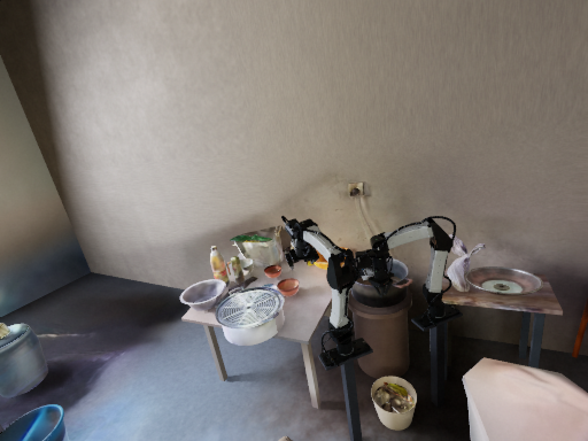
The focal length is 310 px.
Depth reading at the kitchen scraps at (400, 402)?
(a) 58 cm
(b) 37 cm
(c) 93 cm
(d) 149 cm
d
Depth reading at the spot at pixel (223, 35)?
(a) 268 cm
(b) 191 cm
b
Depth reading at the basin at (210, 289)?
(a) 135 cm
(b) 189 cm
b
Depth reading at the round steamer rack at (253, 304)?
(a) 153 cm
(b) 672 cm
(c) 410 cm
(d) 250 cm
a
